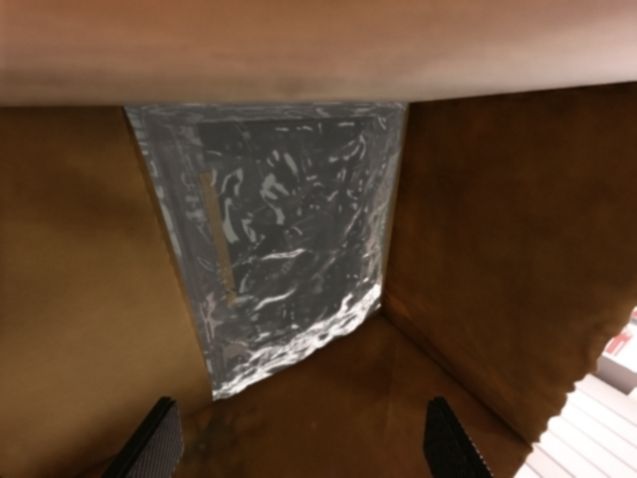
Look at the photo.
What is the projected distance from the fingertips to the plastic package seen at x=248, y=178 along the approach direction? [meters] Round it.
0.06 m

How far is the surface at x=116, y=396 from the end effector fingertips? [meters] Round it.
0.15 m

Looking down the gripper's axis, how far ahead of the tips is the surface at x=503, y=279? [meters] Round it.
0.09 m

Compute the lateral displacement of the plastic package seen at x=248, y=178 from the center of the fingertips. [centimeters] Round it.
3 cm left

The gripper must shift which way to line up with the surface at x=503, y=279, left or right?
right

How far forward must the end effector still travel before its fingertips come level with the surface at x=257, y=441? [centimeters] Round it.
8 cm

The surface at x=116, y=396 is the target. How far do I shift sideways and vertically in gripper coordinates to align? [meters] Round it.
0.12 m left; 0.06 m down

